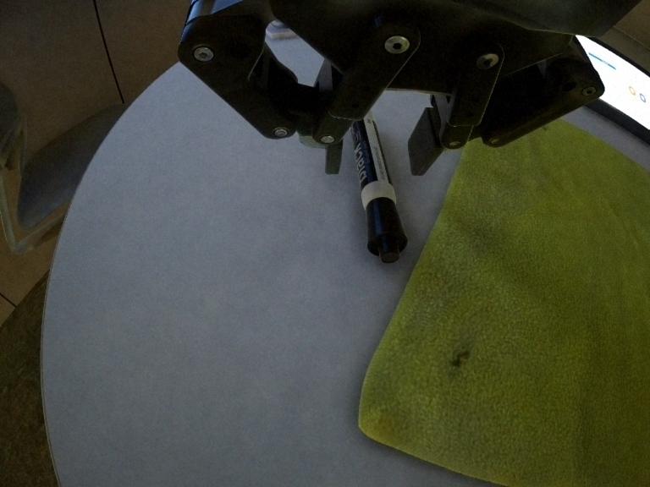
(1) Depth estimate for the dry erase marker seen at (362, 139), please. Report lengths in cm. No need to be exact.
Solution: Around 17cm
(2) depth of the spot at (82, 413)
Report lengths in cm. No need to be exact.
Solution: Around 9cm
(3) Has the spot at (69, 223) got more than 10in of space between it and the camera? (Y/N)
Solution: N
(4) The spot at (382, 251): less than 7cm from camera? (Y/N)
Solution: N
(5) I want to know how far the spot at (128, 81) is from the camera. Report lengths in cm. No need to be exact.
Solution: Around 92cm
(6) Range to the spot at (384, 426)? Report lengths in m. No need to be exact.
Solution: Around 0.09m
